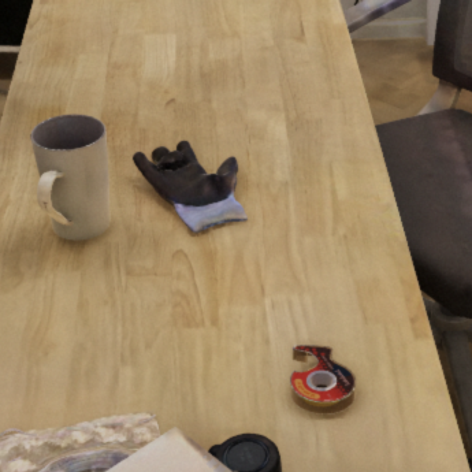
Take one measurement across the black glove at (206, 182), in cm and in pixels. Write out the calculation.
Actual size ≈ 10.1 cm
Edge pixels: (158, 194), (236, 175)
Size in pixels = √((236 − 158)² + (194 − 175)²) = 80 px
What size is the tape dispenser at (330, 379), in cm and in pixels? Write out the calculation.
Actual size ≈ 6.4 cm
Edge pixels: (290, 379), (355, 379)
Size in pixels = 355 − 290 = 65 px
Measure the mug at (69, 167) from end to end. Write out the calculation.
Actual size ≈ 14.5 cm
Edge pixels: (67, 115), (74, 240)
Size in pixels = √((74 − 67)² + (240 − 115)²) = 125 px
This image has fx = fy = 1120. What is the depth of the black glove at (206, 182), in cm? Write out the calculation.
Depth = focal length × actual size ÷ size in pixels = 1120 × 10.1 ÷ 80 = 141.4 cm
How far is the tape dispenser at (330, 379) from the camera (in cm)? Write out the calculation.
Depth = focal length × actual size ÷ size in pixels = 1120 × 6.4 ÷ 65 = 110.3 cm
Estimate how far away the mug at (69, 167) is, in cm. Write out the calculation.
Depth = focal length × actual size ÷ size in pixels = 1120 × 14.5 ÷ 125 = 129.9 cm
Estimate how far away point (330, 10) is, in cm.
183.4
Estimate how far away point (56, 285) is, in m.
1.244
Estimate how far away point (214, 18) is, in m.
1.811
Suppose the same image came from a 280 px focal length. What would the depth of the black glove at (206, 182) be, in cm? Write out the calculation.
Depth = focal length × actual size ÷ size in pixels = 280 × 10.1 ÷ 80 = 35.4 cm
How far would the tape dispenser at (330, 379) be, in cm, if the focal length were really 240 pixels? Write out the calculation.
Depth = focal length × actual size ÷ size in pixels = 240 × 6.4 ÷ 65 = 23.6 cm
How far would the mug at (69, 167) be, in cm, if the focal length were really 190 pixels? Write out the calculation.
Depth = focal length × actual size ÷ size in pixels = 190 × 14.5 ÷ 125 = 22.0 cm
